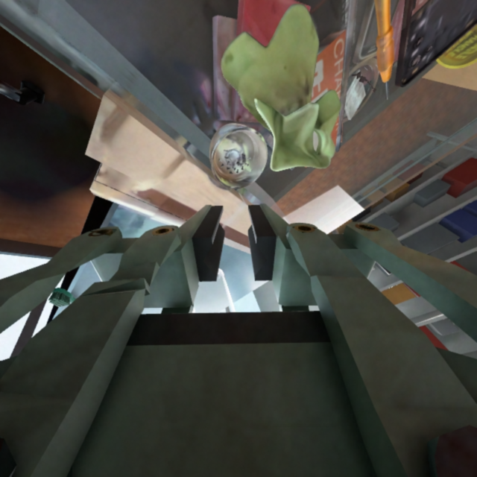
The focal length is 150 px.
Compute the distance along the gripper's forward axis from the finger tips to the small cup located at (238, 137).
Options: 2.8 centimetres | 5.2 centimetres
5.2 centimetres
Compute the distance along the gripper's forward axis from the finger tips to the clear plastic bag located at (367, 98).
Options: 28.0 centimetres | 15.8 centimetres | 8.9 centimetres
8.9 centimetres
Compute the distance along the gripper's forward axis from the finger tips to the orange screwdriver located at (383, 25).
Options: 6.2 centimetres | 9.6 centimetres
6.2 centimetres
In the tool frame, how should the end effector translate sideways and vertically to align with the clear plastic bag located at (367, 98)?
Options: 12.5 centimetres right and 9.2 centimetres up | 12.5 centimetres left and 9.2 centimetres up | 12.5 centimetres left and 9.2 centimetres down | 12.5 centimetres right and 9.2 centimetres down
12.5 centimetres right and 9.2 centimetres up
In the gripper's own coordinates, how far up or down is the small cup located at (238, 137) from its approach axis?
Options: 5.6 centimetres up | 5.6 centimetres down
5.6 centimetres up
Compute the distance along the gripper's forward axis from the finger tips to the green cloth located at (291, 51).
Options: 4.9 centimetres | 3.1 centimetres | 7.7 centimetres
4.9 centimetres
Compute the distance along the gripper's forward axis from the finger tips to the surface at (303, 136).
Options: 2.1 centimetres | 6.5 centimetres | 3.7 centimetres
6.5 centimetres
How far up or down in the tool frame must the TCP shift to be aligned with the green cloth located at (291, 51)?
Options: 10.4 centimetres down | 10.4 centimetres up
10.4 centimetres up
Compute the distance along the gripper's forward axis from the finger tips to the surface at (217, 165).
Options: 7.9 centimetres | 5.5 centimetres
5.5 centimetres
